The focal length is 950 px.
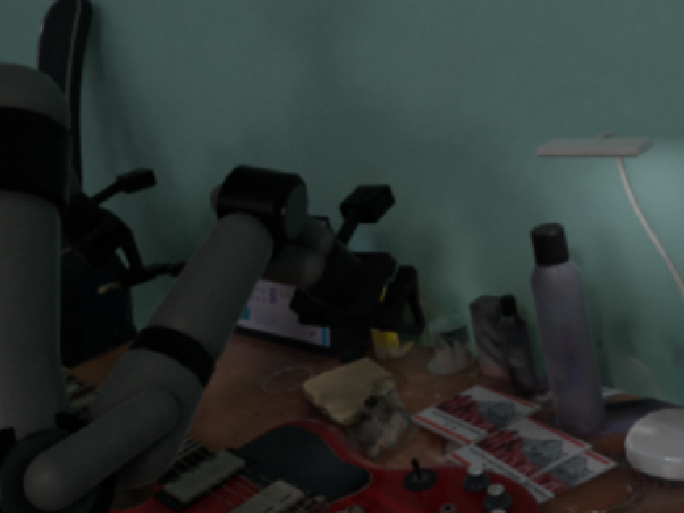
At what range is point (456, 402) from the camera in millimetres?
1098

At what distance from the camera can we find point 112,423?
0.651m

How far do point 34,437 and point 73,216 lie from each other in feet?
2.201

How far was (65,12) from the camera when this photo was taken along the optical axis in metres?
1.638

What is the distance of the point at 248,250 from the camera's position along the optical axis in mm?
774

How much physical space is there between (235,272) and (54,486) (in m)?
0.211

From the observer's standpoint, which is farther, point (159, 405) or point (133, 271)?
point (133, 271)

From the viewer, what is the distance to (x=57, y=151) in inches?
27.58

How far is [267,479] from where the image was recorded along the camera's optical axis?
2.986 ft

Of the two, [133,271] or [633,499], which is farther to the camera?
[133,271]

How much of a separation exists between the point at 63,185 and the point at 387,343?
627 mm

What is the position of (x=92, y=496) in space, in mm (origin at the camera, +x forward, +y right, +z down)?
(648, -155, 148)

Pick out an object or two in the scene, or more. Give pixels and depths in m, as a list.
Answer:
- flat printed rectangle (532, 447): 0.970 m
- flat printed rectangles (484, 408): 1.069 m
- tall spray can (555, 300): 0.932 m

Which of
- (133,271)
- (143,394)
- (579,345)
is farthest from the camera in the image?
(133,271)

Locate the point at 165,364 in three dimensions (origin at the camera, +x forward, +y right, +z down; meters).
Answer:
(0.703, -0.123, 0.074)

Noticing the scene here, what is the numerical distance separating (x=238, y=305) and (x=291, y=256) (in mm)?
124

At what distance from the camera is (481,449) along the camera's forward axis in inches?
39.04

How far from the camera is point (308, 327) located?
133.4 centimetres
